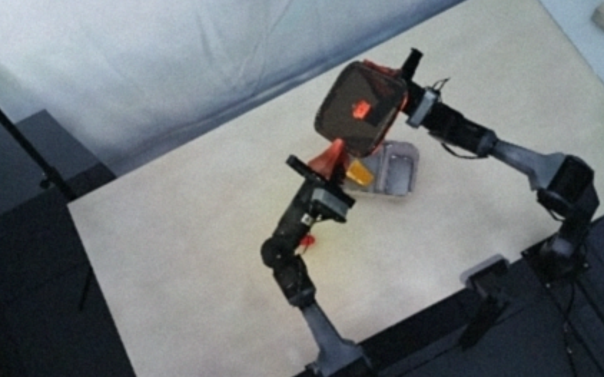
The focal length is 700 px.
* **nearest pick (the spot at pixel (201, 310), the dark lid at (375, 106)):** dark lid at (375, 106)
* **the dark lid at (375, 106) to the spot at pixel (564, 253) dist (metres):** 0.6
* **the spot at pixel (577, 82)-the spot at pixel (564, 253) closer to camera:** spot at pixel (564, 253)
* **estimated depth of the spot at pixel (198, 194) (metres):** 1.9
* **range to the spot at pixel (348, 271) (metres):** 1.8
